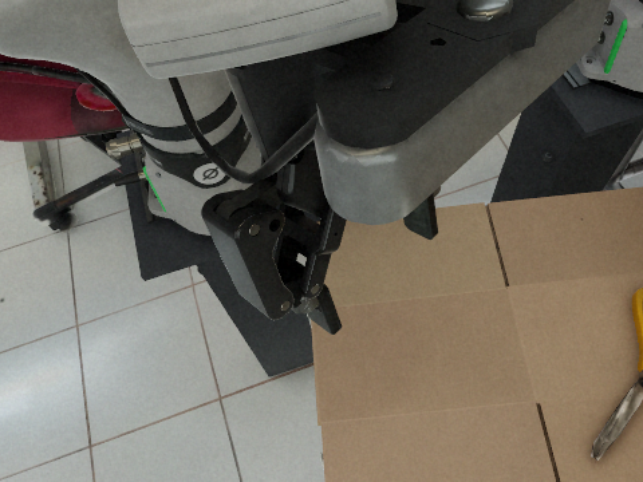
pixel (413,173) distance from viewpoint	13.6 cm
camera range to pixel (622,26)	66.1 cm
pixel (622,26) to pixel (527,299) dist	36.3 cm
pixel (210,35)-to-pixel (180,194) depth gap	49.1 cm
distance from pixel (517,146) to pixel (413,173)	95.2 cm
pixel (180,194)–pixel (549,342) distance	43.2 cm
